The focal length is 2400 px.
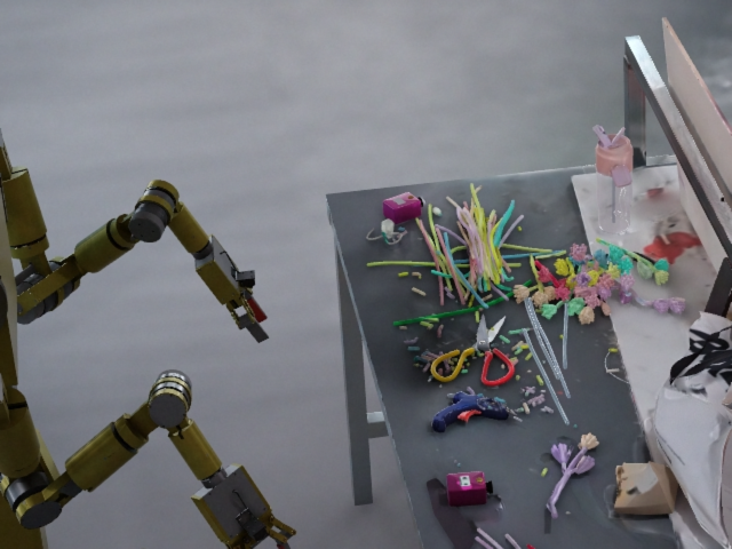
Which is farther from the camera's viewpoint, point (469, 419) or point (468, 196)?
point (468, 196)

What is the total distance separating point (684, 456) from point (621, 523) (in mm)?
150

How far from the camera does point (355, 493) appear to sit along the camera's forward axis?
5.247 metres

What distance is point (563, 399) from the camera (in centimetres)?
424.0

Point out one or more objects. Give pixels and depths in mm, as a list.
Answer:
- metal rail (643, 80): 4668 mm
- blue glue gun (496, 410): 4185 mm
- beige paper bag (644, 488): 3921 mm

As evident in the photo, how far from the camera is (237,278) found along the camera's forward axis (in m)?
4.471

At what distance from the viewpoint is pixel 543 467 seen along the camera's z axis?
4077 mm

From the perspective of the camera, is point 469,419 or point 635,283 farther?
point 635,283

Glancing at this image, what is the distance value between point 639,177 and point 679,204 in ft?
0.428

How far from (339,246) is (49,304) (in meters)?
0.625

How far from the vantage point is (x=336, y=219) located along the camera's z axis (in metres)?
4.808

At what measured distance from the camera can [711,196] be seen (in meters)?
4.257

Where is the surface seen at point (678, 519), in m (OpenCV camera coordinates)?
(0.511, 0.401, 3.924)

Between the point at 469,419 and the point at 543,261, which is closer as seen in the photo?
the point at 469,419

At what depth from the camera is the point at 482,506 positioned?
3996 millimetres

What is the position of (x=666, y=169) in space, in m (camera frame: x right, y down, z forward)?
(0.611, -0.213, 4.887)

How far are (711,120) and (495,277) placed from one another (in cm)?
51.9

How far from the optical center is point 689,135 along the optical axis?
4445 millimetres
